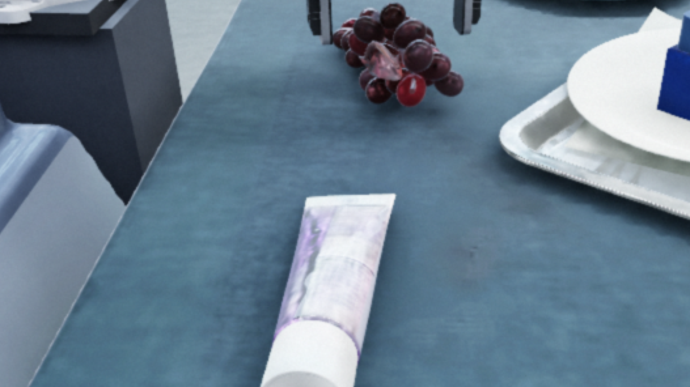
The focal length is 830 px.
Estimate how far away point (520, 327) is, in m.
0.361
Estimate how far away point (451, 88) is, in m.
0.518
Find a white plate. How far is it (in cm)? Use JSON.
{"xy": [612, 80], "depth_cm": 54.3}
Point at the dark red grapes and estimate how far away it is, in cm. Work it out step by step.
Location: (405, 59)
Opposite edges: (360, 84), (433, 37)
Size in pixels = √((433 - 360)² + (84 - 37)²) = 87 px
Real size ≈ 5.6 cm
Distance = focal length × real size / size in pixels = 830 × 5.6 / 87 = 53.4 cm
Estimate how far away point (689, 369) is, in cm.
34.0
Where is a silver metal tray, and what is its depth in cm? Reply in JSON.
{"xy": [528, 139], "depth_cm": 48.7}
